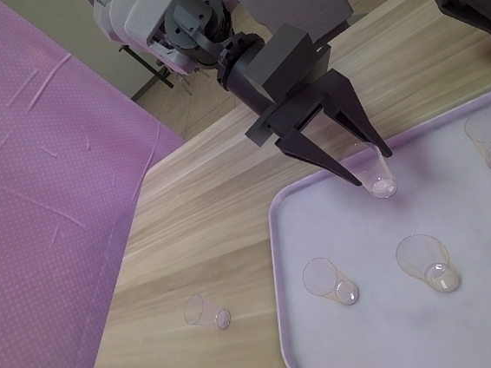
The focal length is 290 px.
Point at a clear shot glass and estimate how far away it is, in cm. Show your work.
Location: (193, 313)
Opposite edges: (184, 308), (229, 314)
Size in pixels = sqrt((229 - 184)^2 + (314 - 308)^2) = 45 px
Real size ≈ 5.8 cm
Depth = focal length * real size / size in pixels = 290 * 5.8 / 45 = 37.4 cm
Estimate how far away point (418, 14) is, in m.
0.41
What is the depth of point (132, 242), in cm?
66.6
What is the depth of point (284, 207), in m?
0.40
